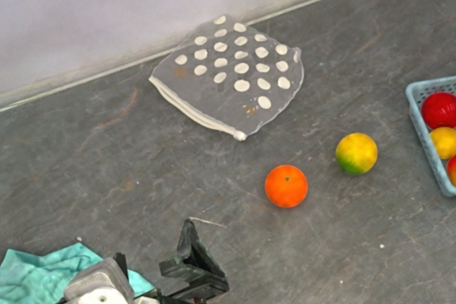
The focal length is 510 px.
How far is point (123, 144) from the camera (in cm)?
101.6
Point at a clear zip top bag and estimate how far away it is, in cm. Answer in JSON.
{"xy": [216, 59], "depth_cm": 108.5}
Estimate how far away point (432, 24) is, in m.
1.144
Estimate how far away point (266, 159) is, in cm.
98.9
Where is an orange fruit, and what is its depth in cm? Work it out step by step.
Pixel: (287, 183)
Opposite edges: (265, 186), (307, 186)
Size in the image = 307 - 265 = 42 px
True size: about 7.5 cm
Distance from the camera = focal length * true size / size in the image = 510 * 7.5 / 42 = 91.1 cm
